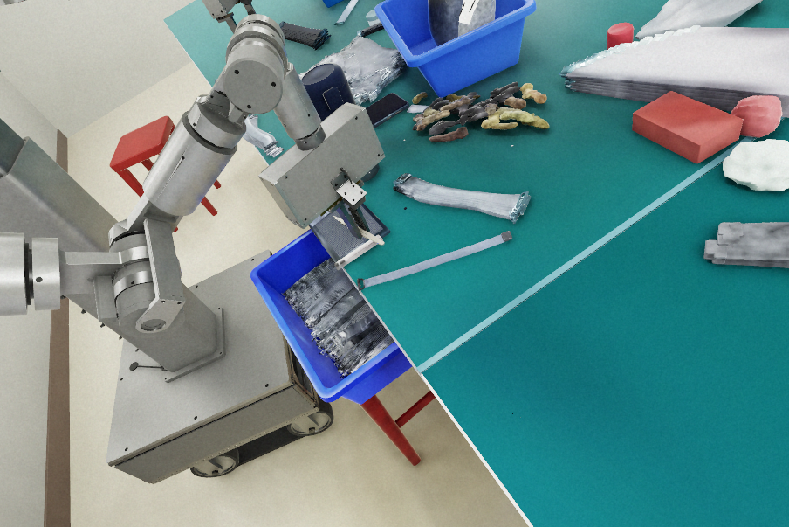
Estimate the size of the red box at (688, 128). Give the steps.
True size ≈ 13.3 cm
Endpoints: (639, 109), (728, 145)
Size in pixels = √((728 - 639)² + (145 - 109)²) = 96 px
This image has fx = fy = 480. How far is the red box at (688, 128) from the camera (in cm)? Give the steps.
Distance from the camera = focal length × true size / size in pixels = 480 × 13.3 / 96 = 66.5 cm
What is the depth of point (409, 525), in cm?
127.2
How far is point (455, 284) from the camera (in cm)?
70.7
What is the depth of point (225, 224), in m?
2.475
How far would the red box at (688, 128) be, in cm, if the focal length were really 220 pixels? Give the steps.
Distance from the camera = focal length × true size / size in pixels = 220 × 13.3 / 96 = 30.5 cm
